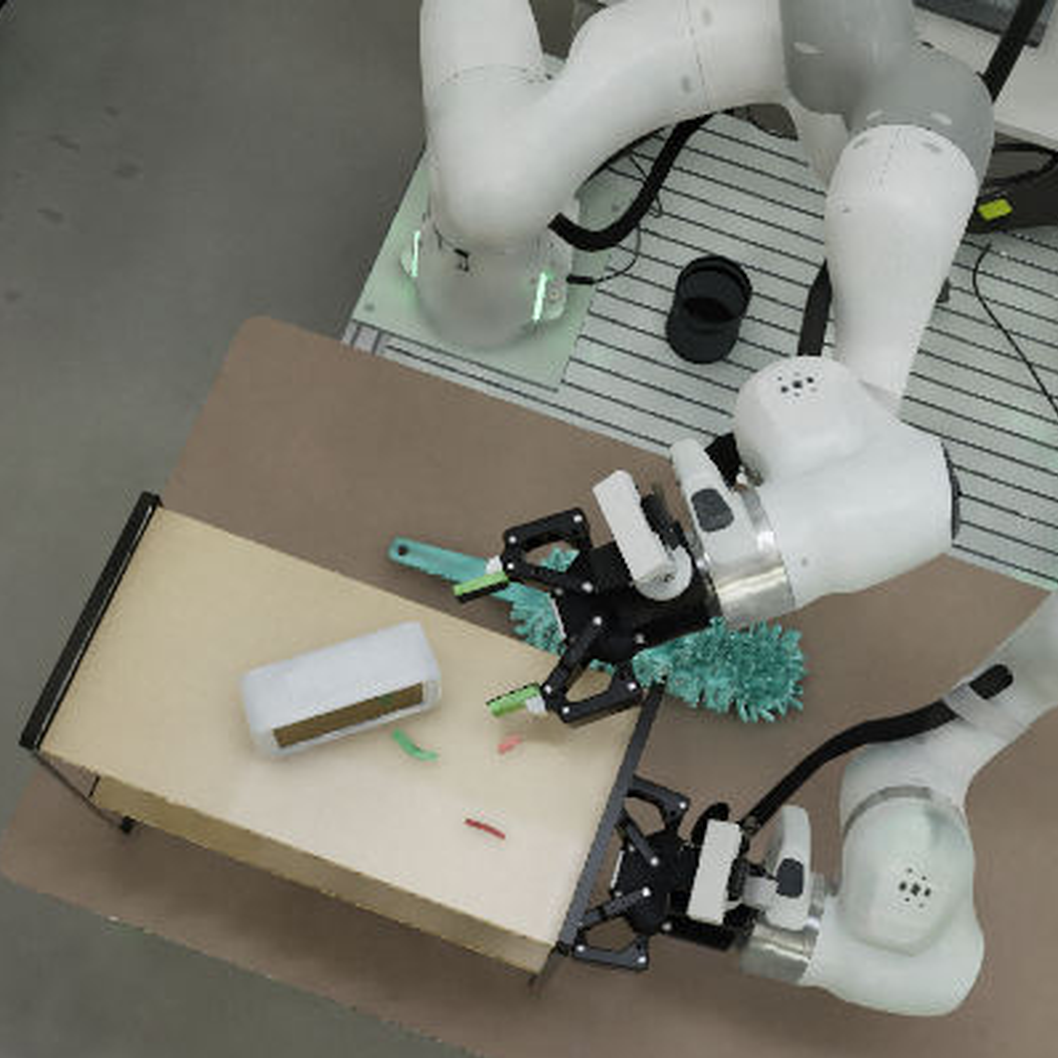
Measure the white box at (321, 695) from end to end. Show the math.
True size ≈ 13.2 cm
Edges: (247, 719), (435, 659)
Size in pixels = sqrt((435 - 247)^2 + (719 - 659)^2) = 197 px
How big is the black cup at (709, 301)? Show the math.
True size ≈ 11.9 cm
Edges: (690, 361), (724, 258)
Size in pixels = sqrt((724 - 690)^2 + (361 - 258)^2) = 108 px
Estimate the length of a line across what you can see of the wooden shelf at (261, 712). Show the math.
True size ≈ 41.2 cm
Edges: (69, 640), (608, 842)
Size in pixels = sqrt((608 - 69)^2 + (842 - 640)^2) = 576 px
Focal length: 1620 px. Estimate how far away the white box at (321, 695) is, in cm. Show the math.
Depth = focal length * true size / size in pixels = 1620 * 13.2 / 197 = 108.5 cm
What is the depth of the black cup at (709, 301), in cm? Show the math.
Depth = focal length * true size / size in pixels = 1620 * 11.9 / 108 = 178.5 cm
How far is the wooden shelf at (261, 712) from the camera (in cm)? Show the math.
Depth = focal length * true size / size in pixels = 1620 * 41.2 / 576 = 115.9 cm
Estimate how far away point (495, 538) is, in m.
1.567
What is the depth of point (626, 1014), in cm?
144.2
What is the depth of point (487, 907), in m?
1.122
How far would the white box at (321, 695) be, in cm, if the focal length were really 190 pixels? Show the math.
Depth = focal length * true size / size in pixels = 190 * 13.2 / 197 = 12.7 cm
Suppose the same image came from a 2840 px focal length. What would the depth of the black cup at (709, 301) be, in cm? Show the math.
Depth = focal length * true size / size in pixels = 2840 * 11.9 / 108 = 312.9 cm
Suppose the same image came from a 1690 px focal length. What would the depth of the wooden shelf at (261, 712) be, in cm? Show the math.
Depth = focal length * true size / size in pixels = 1690 * 41.2 / 576 = 120.9 cm
